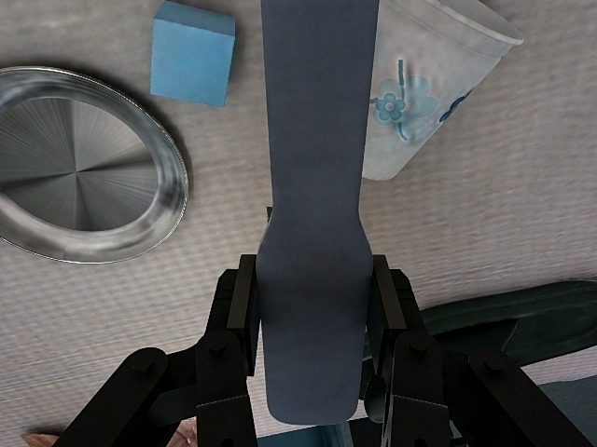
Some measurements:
Q1. Which is further into the scene, pixel (413, 393) or the blue cube at (190, 48)?
A1. the blue cube at (190, 48)

Q2. Which is further into the scene, the gray spatula at (317, 107) or the plate at (64, 169)?
A2. the plate

Q3. Which is further into the scene, pixel (270, 87) or pixel (245, 73)?
A3. pixel (245, 73)

Q4. Which is further into the scene, pixel (447, 327) or pixel (132, 142)?
A4. pixel (447, 327)

Q5. Which is further into the scene, pixel (480, 284) or pixel (591, 169)?
A5. pixel (480, 284)

Q6. Length of the straight line joining the plate at (64, 169) and the blue cube at (190, 48) (centimeters)?
A6. roughly 12.6cm

Q7. how far between the gray spatula at (317, 107) and pixel (270, 87)
Answer in centimeters.
A7. roughly 1.2cm

Q8. Determine the distance from pixel (132, 142) to pixel (480, 284). Answer in centimeters.
A8. roughly 31.1cm

